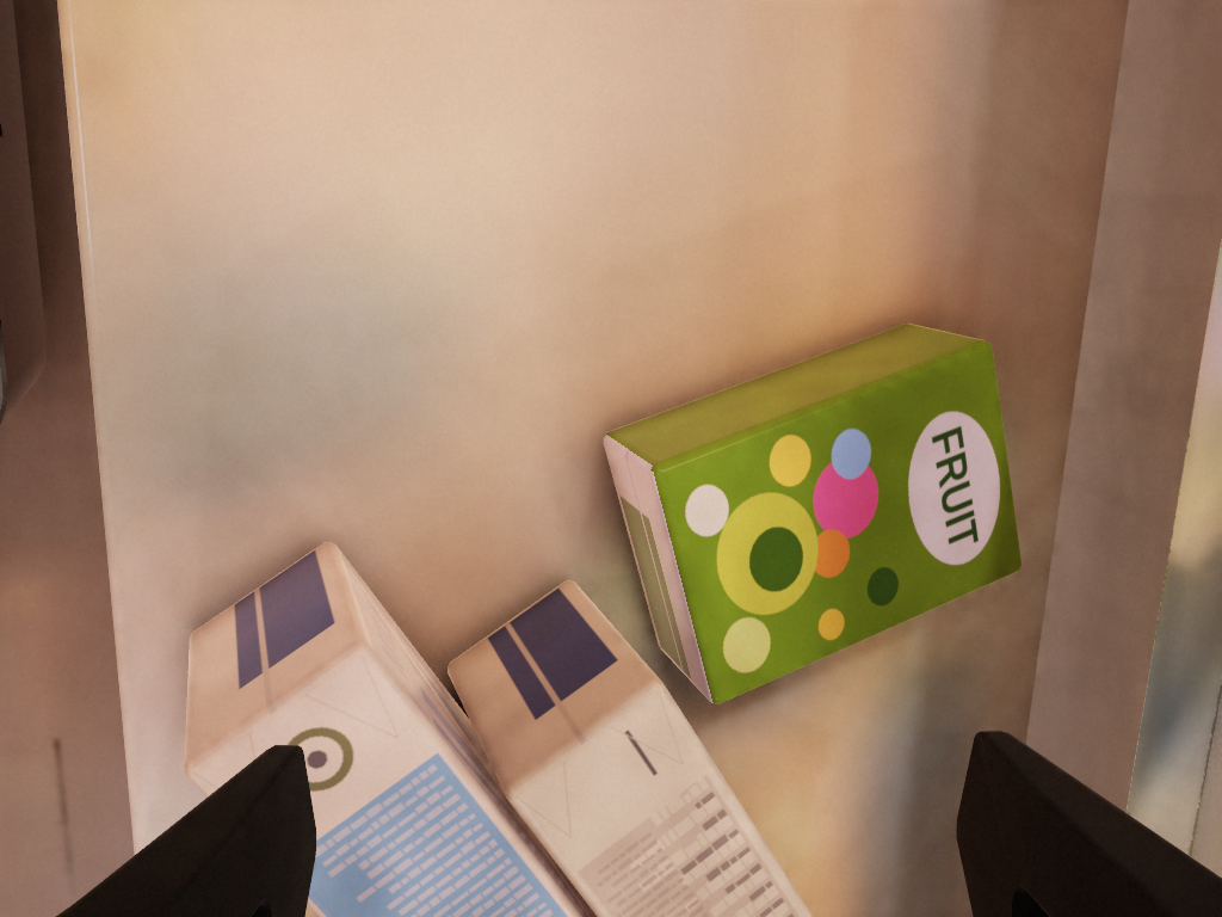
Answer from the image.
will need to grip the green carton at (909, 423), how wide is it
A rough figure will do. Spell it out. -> ten centimetres
